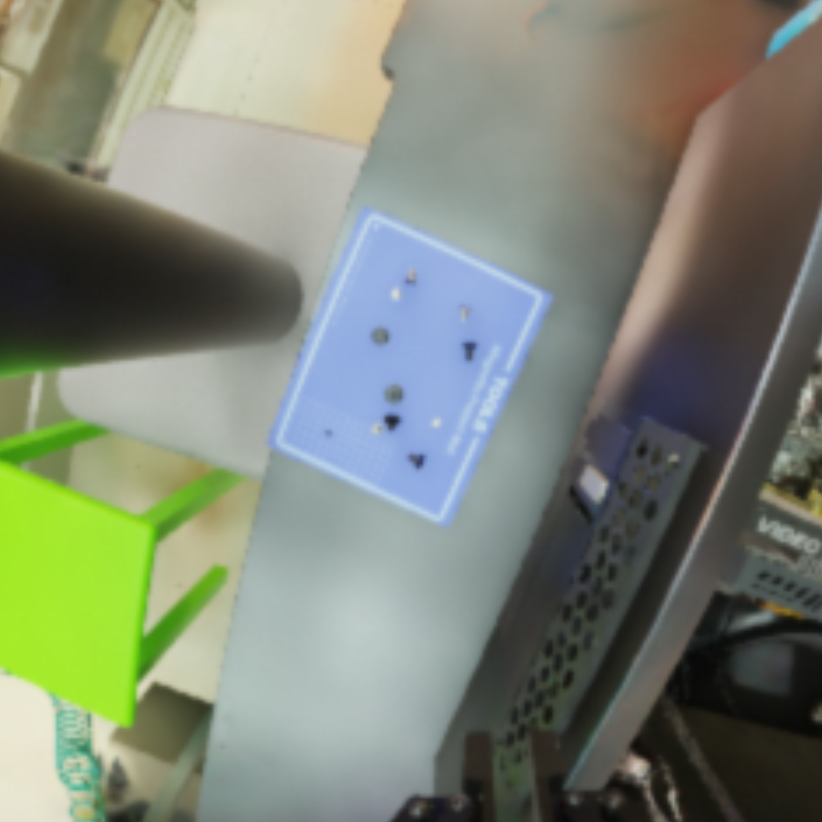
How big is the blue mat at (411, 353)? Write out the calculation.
Physical size ≈ 14.1 cm
Endpoints: (353, 482), (459, 248)
Size in pixels = √((459 − 353)² + (482 − 248)²) = 257 px
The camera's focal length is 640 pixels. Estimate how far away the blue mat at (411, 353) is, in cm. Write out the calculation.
Distance from the camera = focal length × physical size / size in pixels = 640 × 14.1 / 257 = 35.1 cm
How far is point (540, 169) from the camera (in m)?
0.310
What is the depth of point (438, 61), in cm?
29.4
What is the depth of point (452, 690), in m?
0.387
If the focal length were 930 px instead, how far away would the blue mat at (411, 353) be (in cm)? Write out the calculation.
Distance from the camera = focal length × physical size / size in pixels = 930 × 14.1 / 257 = 51.0 cm
